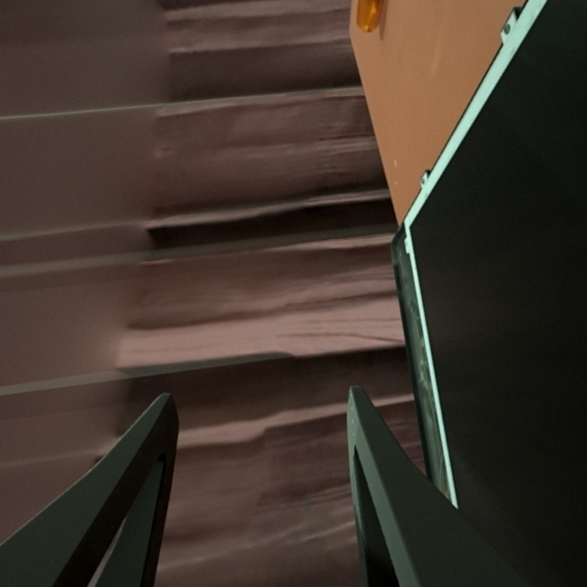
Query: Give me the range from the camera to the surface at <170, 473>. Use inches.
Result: 5.0 inches
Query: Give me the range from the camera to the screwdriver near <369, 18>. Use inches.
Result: 21.1 inches
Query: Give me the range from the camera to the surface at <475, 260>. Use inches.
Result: 10.8 inches
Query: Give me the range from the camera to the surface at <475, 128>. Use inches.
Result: 10.2 inches
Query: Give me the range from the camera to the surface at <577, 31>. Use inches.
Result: 6.7 inches
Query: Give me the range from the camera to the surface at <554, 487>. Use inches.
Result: 8.3 inches
